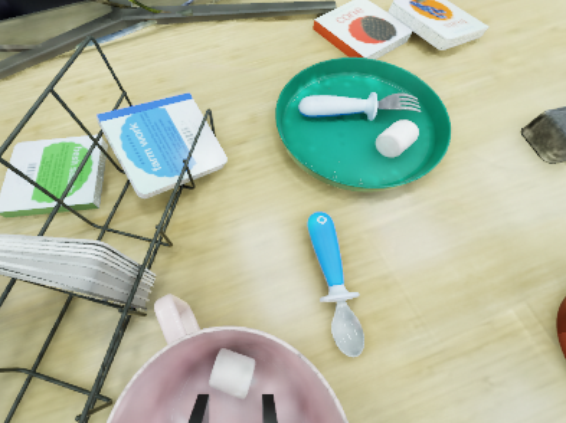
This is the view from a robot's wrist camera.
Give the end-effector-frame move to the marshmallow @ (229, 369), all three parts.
left 0.2 inches, then up 0.6 inches, then forward 0.9 inches
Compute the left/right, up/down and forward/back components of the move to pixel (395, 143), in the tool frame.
right 6.1 inches, then up 8.1 inches, then forward 3.4 inches
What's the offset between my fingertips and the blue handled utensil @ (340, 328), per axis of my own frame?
right 3.4 inches, then up 1.3 inches, then forward 2.3 inches
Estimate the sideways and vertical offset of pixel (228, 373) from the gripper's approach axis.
left 0.2 inches, then up 0.5 inches
